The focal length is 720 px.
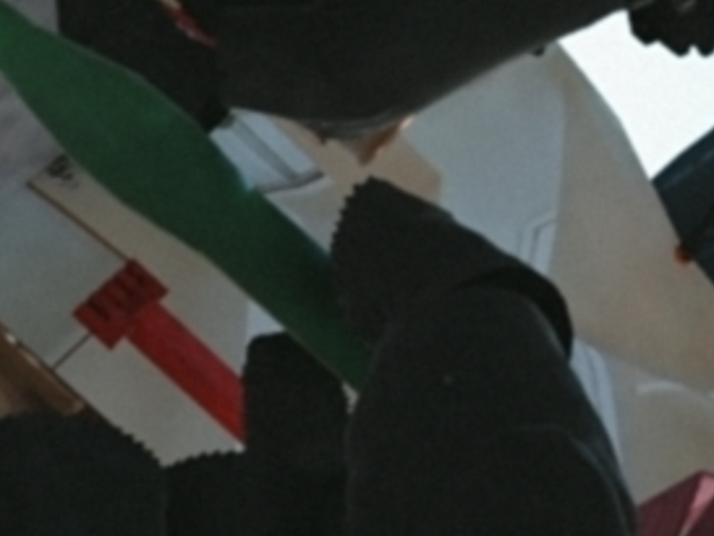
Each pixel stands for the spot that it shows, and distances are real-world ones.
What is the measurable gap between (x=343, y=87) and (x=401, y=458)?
0.117 m

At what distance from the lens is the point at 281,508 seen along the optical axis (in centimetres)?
6.1

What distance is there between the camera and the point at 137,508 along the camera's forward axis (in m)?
0.051

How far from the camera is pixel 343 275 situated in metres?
0.093

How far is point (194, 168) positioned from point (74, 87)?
23 millimetres

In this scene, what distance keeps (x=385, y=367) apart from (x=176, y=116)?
0.195 feet

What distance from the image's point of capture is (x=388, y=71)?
0.157 metres

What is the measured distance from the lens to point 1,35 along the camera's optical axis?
0.102 meters

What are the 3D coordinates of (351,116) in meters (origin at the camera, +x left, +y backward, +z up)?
(0.001, -0.167, 0.036)

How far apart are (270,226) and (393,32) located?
6.9 centimetres

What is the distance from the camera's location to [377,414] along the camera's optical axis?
0.063m

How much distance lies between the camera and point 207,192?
104 millimetres

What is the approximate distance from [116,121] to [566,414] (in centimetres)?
7.6

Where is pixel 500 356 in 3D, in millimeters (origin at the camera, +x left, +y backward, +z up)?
(-13, -62, -8)

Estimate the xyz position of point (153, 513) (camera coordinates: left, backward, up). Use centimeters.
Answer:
(1.6, -5.3, -2.0)

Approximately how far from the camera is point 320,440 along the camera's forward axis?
0.117m

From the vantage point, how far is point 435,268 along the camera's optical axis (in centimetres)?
7.8

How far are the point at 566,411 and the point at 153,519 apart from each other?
3.5 cm
